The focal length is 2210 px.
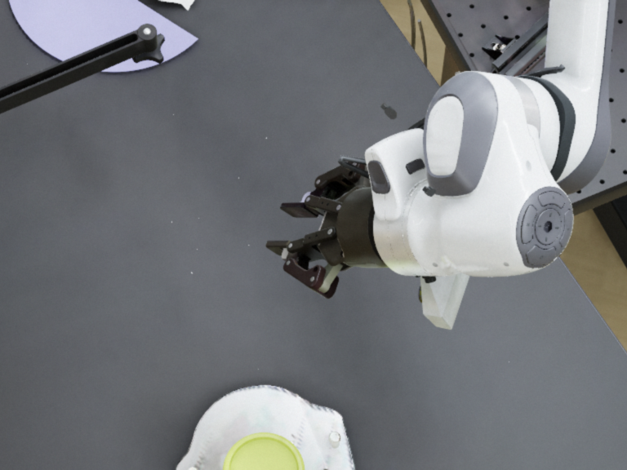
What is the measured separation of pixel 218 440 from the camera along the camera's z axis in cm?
235.3

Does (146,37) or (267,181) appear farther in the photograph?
(267,181)

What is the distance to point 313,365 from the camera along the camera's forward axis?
2.417m

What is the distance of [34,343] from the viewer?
7.946ft

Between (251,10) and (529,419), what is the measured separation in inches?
23.77

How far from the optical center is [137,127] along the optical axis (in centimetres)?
254.7

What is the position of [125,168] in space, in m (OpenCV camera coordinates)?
(-0.215, -0.076, 2.522)

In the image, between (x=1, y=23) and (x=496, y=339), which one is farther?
(x=1, y=23)

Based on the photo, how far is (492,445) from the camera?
237.9 cm

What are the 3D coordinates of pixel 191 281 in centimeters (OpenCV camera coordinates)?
(-13.6, 5.2, 245.9)

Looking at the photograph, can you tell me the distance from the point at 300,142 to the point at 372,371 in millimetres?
297

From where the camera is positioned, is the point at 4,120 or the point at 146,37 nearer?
the point at 146,37

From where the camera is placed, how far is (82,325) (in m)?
2.432

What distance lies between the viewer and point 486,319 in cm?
244.6

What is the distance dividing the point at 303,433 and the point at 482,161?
0.561 metres

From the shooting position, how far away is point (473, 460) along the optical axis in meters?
2.371

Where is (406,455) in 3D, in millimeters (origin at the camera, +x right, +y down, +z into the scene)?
(100, 237, 2372)

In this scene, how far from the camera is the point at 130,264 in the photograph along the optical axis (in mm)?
2467

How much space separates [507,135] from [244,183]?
66.9 cm

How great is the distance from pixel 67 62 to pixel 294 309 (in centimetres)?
37.9

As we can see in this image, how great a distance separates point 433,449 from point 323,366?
0.152m
